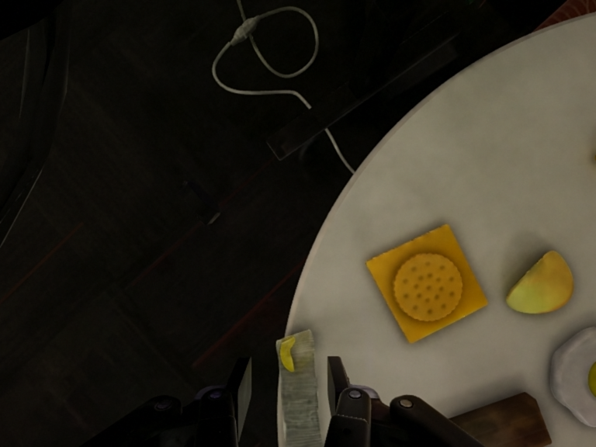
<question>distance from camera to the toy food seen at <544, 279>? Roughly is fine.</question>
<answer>20 centimetres.</answer>
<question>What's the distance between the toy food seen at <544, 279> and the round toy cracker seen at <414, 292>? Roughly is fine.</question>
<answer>9 centimetres.</answer>
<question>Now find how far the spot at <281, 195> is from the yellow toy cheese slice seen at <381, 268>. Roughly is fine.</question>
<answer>75 centimetres.</answer>
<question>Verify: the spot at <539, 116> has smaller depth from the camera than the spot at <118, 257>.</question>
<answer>Yes.</answer>
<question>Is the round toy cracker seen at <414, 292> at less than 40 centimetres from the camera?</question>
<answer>Yes.</answer>
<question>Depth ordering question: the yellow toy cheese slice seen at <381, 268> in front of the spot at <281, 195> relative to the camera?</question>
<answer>Yes.</answer>
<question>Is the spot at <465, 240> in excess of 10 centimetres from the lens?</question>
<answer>Yes.</answer>
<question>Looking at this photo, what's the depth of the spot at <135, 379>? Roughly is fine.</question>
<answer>94 centimetres.</answer>
